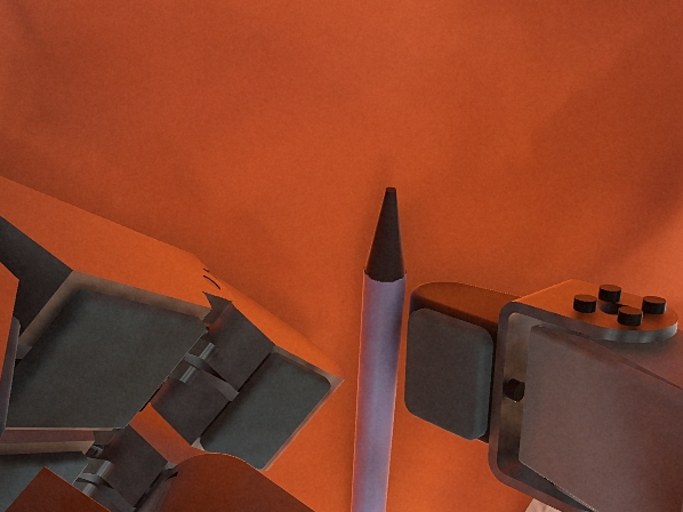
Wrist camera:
Q: How far off is pixel column 612, row 303 from whoever took this picture?
A: 14.2 cm
Q: How far away from the viewer does pixel column 78, row 378 sit?
A: 11.6 cm
Q: distance from camera to pixel column 366, row 502?
A: 19.3 cm
